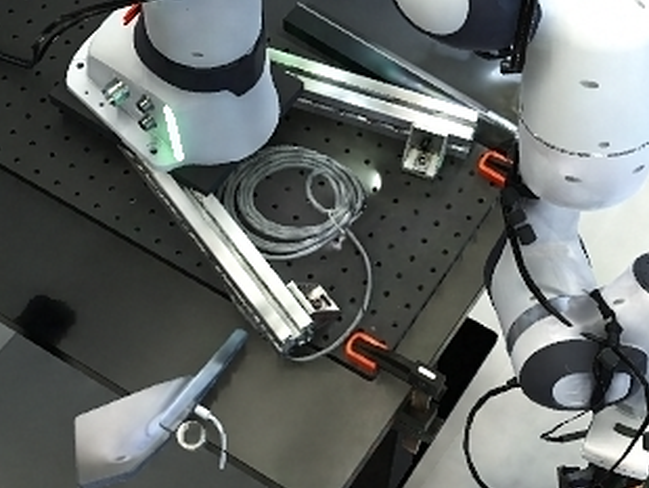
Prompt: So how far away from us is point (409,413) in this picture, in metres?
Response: Around 1.47 meters

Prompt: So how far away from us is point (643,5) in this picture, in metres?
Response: Around 1.01 meters

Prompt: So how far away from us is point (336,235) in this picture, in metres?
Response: Around 1.51 meters

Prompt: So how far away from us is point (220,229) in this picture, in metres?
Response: Around 1.49 meters

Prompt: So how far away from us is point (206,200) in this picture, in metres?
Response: Around 1.49 meters

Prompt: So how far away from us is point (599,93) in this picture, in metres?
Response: Around 1.02 meters

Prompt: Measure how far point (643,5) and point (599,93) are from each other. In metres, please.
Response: Around 0.07 meters

